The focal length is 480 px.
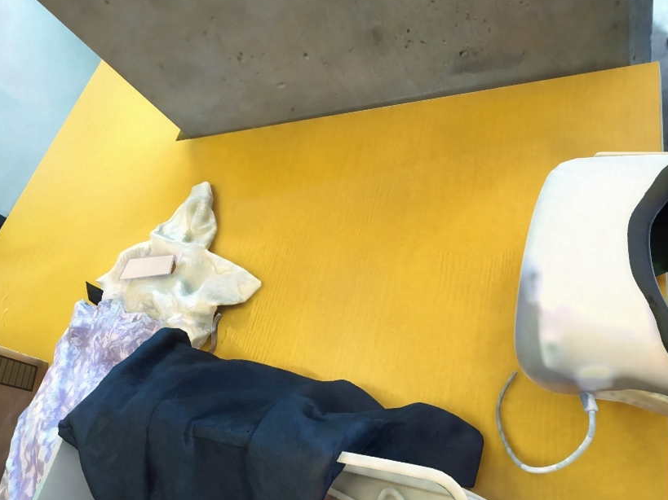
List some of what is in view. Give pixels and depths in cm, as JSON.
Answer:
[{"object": "cream cloth", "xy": [184, 243], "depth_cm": 74.0}, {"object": "dark blue garment", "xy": [258, 460], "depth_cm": 33.8}, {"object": "vr headset", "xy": [621, 241], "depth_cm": 29.2}]

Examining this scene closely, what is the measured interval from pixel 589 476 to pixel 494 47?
0.47m

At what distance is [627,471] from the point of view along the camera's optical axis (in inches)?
14.14

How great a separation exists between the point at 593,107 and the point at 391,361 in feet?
1.20

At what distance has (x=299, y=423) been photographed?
1.116 feet

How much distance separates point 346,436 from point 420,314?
223 mm

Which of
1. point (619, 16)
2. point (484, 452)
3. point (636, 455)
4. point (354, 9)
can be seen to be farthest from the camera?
point (354, 9)

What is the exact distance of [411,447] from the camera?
1.251ft

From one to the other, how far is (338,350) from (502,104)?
0.37 meters

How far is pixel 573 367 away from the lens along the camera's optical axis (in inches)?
11.37

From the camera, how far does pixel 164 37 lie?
700 mm

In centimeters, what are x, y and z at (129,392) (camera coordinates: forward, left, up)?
(42.9, 17.4, -12.3)

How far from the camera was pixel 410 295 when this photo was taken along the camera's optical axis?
53.3 centimetres

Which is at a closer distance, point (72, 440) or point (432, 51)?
point (72, 440)

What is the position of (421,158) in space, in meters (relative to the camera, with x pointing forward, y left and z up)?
(0.621, -0.115, 0.118)

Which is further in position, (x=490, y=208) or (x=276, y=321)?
(x=276, y=321)

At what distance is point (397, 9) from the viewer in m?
0.56

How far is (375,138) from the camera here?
0.68 metres
